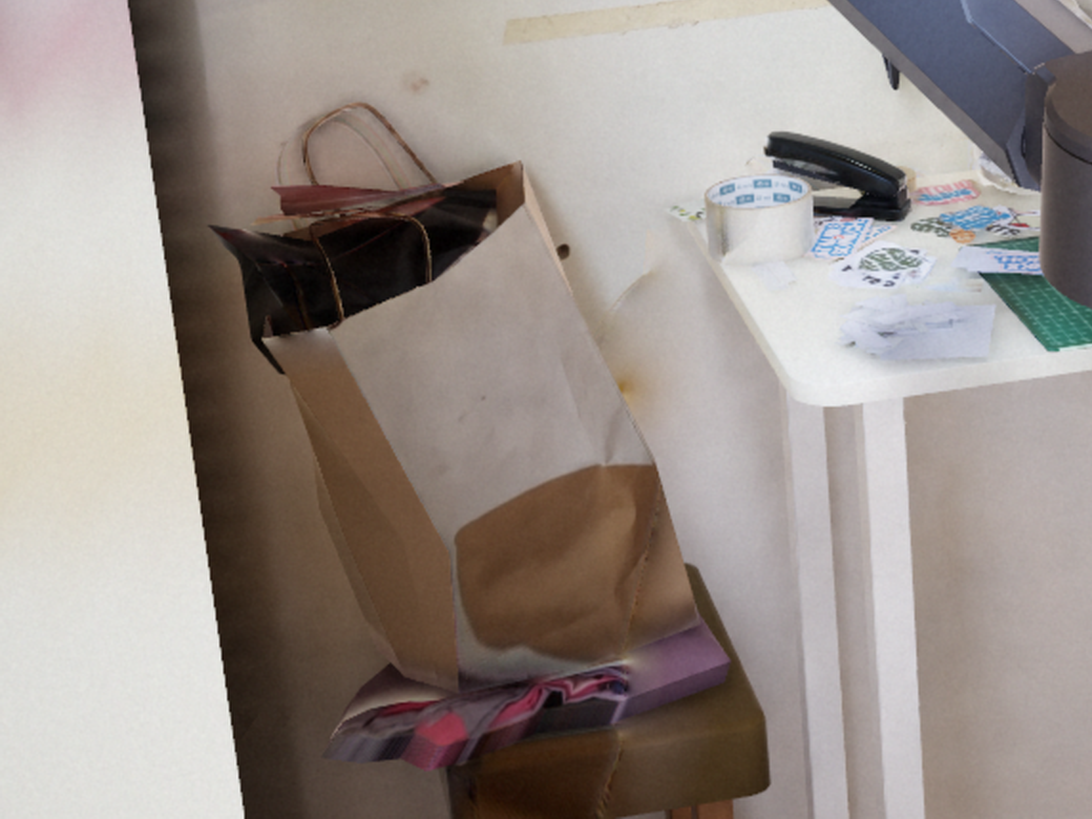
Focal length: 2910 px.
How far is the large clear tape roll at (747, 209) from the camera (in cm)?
217.6
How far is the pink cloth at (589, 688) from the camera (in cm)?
216.4
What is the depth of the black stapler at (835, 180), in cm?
227.9
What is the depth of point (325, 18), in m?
2.22
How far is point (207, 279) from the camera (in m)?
2.27
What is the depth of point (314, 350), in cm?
202.9
